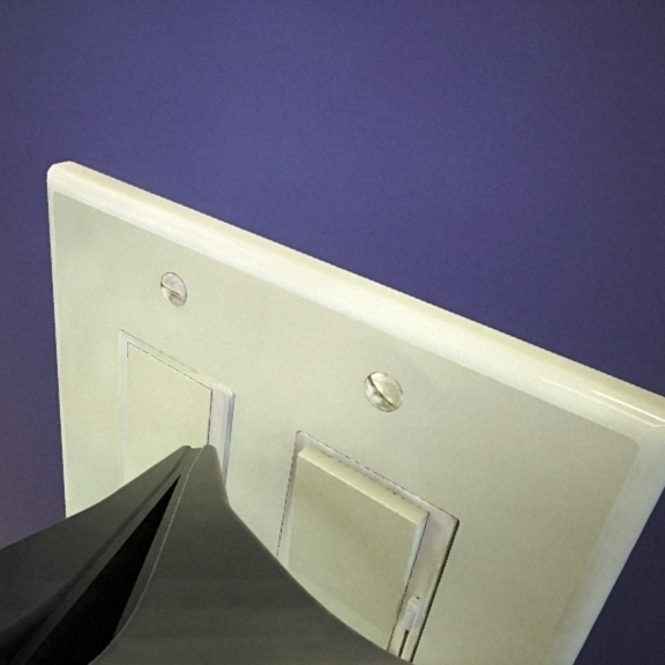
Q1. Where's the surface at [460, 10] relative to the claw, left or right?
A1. That's right.

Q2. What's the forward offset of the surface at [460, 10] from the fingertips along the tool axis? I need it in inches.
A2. 0.8 inches ahead.

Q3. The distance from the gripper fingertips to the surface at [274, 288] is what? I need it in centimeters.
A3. Around 3.3 centimeters to the surface at [274, 288].

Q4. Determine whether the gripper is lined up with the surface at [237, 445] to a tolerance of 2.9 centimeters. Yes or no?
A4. Yes

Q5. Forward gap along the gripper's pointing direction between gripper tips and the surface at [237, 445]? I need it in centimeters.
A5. About 1.3 centimeters, forward only.

